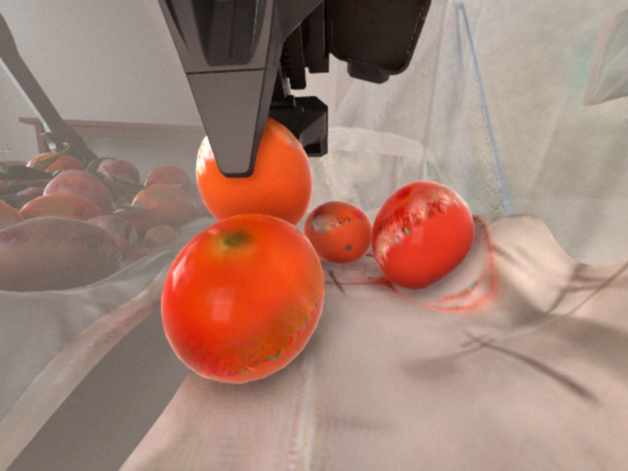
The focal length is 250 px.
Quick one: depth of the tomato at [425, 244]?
4.8in
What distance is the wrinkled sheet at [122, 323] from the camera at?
2.6in
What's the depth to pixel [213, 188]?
3.7in
